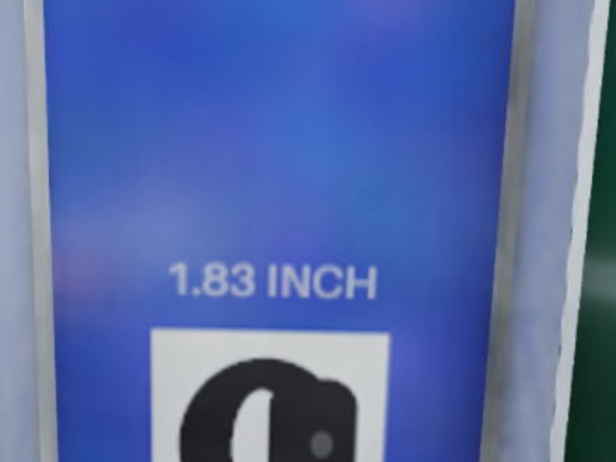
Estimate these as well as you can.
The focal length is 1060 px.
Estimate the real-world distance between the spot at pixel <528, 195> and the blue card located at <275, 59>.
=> approx. 0.037 meters
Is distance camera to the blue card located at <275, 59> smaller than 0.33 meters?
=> yes
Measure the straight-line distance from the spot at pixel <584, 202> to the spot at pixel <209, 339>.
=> approx. 0.055 meters
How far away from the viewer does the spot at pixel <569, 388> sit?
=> approx. 0.123 meters
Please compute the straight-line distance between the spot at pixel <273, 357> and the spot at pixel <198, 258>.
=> approx. 0.018 meters
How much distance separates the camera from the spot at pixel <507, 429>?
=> approx. 0.147 meters
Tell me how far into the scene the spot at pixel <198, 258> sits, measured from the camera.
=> approx. 0.142 meters
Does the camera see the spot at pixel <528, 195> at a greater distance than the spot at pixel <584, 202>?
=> yes
